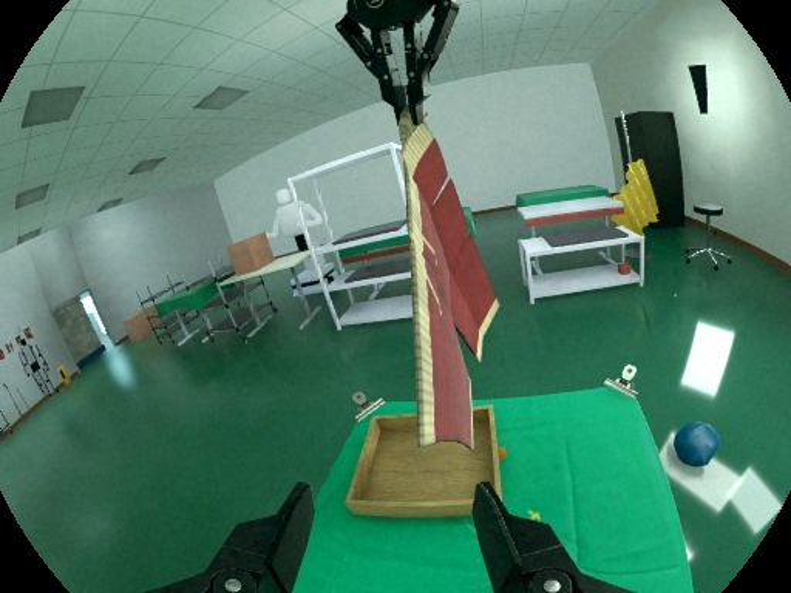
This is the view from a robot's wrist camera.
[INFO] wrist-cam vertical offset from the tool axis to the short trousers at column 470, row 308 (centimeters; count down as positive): -3.6
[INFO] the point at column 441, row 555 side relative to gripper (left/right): right
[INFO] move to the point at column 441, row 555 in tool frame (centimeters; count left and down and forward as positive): -6.4, 29.5, 19.8
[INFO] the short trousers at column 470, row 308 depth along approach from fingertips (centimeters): 35.2
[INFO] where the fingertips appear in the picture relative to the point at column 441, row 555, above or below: above
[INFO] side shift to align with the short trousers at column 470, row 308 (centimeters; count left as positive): -11.3
